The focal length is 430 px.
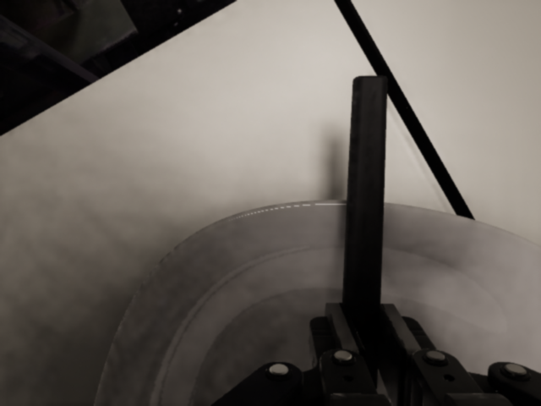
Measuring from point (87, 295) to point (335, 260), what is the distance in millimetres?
118

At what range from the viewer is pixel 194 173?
0.200 metres

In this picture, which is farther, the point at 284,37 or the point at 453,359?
the point at 284,37

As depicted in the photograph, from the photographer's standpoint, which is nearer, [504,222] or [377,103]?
[377,103]

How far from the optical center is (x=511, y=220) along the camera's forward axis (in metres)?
0.196

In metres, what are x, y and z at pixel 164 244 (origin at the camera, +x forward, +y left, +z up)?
(0.200, 0.050, -0.020)

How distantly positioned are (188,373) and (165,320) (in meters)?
0.033

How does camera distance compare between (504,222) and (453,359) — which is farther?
(504,222)

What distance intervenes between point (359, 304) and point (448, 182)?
88mm

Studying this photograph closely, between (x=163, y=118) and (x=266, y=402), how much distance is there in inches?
5.61

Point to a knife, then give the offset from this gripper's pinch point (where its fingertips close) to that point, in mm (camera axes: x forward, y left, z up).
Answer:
(365, 240), offset (-15, 0, 34)

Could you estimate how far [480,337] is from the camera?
0.184 m

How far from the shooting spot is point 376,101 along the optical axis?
138 mm

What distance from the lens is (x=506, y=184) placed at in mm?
196

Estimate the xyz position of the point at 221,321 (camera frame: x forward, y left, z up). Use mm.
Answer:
(184, 21, -52)

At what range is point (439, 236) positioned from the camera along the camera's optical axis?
0.528 ft

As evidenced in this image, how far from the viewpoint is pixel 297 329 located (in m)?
0.195

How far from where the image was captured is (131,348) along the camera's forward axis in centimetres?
16.2
